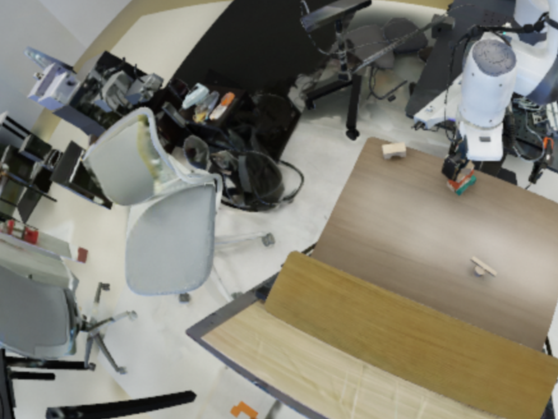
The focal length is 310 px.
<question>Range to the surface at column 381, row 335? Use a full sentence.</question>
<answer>In this image, the depth of the surface at column 381, row 335 is roughly 21.2in.</answer>
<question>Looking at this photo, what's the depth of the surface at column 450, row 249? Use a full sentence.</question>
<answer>Relative to the camera, the surface at column 450, row 249 sits at a depth of 26.1in.</answer>
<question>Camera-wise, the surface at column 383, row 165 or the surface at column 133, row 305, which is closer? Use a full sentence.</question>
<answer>The surface at column 383, row 165 and the surface at column 133, row 305 differ in depth, and the closer of them is the surface at column 383, row 165.</answer>
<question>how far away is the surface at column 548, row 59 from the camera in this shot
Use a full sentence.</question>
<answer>The distance from the camera to the surface at column 548, row 59 comes out to 12.8in.</answer>
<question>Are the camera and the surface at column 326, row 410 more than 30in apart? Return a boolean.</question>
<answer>false</answer>
